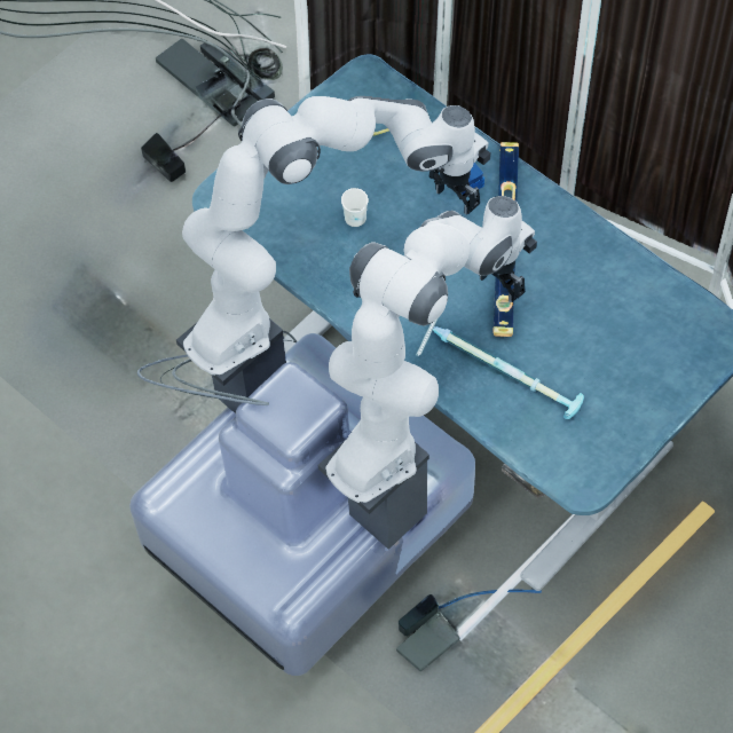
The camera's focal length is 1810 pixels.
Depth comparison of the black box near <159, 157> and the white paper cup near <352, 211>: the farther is the black box.
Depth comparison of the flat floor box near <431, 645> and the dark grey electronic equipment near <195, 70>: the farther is the dark grey electronic equipment.
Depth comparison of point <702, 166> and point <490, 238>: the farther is point <702, 166>.
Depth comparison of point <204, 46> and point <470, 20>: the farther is point <204, 46>.
